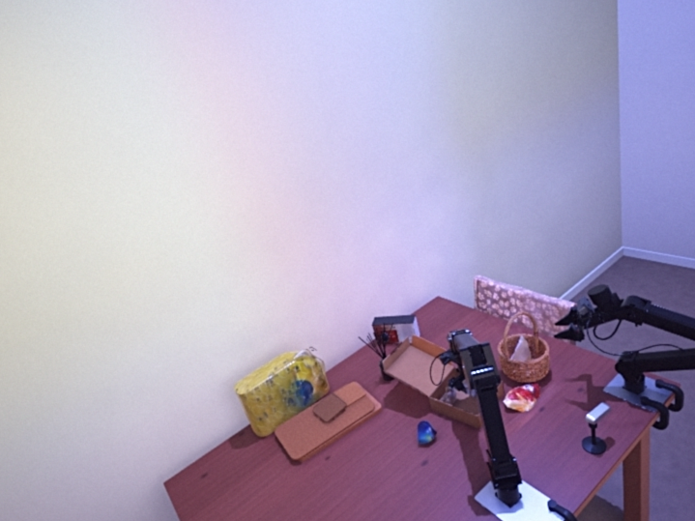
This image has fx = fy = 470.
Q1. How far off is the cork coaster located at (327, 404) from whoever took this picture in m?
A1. ~1.85 m

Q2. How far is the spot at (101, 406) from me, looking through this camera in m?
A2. ~1.64 m

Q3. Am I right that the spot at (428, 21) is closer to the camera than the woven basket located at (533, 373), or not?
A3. No

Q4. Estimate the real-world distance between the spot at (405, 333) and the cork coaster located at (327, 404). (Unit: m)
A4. ~0.50 m

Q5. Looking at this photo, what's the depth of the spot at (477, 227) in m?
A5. ~2.63 m

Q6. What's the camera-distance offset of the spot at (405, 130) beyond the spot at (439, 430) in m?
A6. ~0.53 m

